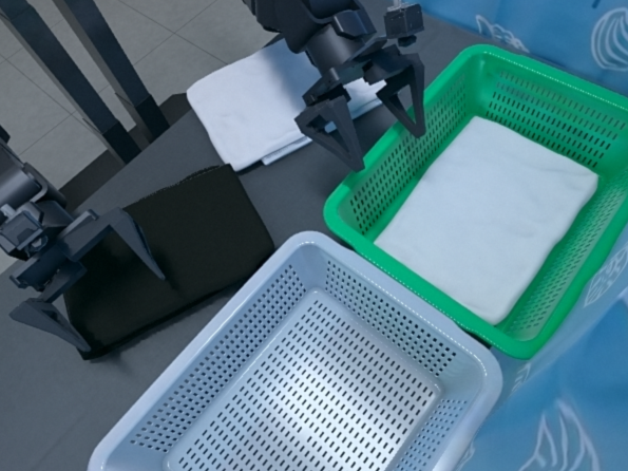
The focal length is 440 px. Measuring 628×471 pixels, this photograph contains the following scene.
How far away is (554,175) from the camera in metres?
0.59

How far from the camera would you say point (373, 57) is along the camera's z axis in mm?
447

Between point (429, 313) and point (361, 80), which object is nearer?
point (429, 313)

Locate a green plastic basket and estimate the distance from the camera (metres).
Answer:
[480, 77], 0.628 metres

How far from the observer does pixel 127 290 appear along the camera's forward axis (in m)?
0.56

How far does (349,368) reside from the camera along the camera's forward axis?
531mm

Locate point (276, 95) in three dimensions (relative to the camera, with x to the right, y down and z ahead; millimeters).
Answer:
(-63, -231, 713)

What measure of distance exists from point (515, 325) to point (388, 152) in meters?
0.25

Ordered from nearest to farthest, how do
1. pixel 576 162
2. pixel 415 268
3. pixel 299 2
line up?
1. pixel 299 2
2. pixel 415 268
3. pixel 576 162

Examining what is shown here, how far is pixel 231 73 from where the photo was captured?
743 mm

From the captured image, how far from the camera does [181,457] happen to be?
1.661ft

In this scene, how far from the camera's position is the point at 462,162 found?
623 millimetres

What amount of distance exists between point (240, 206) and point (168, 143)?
0.22 m

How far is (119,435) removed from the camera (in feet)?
1.42

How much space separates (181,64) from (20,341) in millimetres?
1581

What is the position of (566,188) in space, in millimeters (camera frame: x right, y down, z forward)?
(329, -62, 586)

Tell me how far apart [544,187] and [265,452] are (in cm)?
48.2
